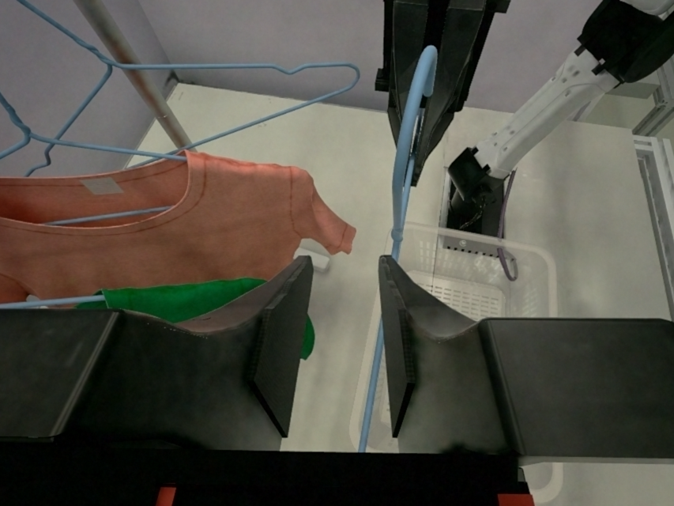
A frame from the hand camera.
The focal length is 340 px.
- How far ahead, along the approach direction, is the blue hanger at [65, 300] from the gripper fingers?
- 2.6 cm.
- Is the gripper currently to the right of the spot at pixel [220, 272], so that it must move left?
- Yep.
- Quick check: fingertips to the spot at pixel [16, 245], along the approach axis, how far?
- 12.2 cm.
